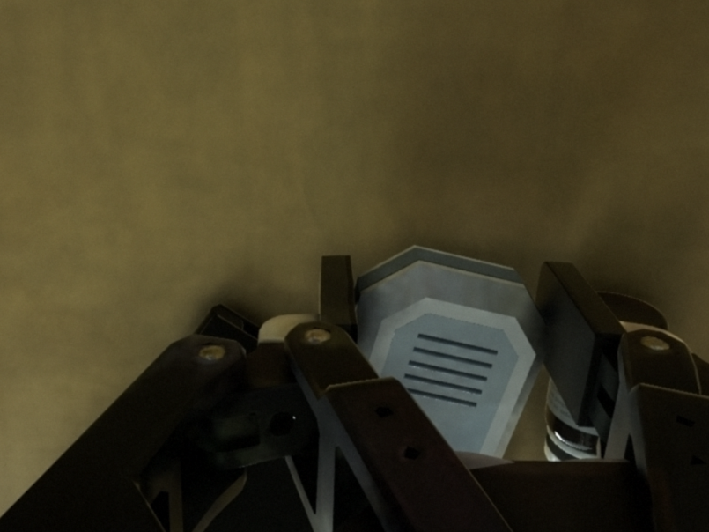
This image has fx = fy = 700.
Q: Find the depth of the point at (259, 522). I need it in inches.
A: 8.1 inches
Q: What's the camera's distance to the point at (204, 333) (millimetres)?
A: 185 millimetres
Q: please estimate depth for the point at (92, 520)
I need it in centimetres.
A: 7.9 centimetres
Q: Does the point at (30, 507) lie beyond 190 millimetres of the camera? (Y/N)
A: N
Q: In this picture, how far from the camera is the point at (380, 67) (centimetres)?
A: 17.0 centimetres
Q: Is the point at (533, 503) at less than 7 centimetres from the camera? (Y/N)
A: N
